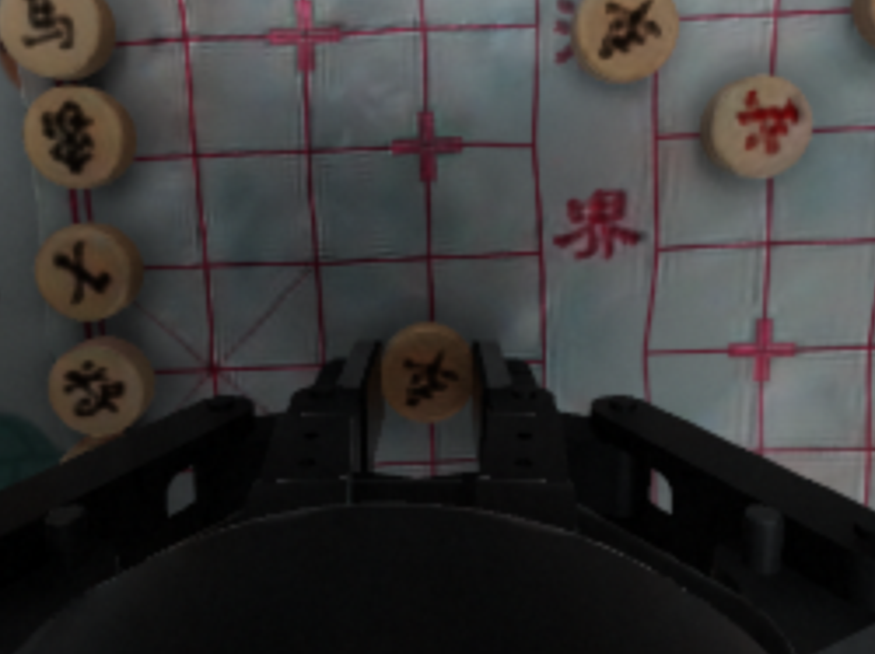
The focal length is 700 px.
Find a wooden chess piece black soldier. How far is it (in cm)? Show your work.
Position in the image: (414, 354)
Endpoints: (427, 321), (427, 423)
Size in the image = 423 − 321 = 102 px
True size ≈ 2.6 cm
Depth = focal length × true size ÷ size in the image = 700 × 2.6 ÷ 102 = 17.8 cm
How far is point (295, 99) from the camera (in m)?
0.18
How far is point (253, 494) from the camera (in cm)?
8.4
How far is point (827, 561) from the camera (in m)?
0.09
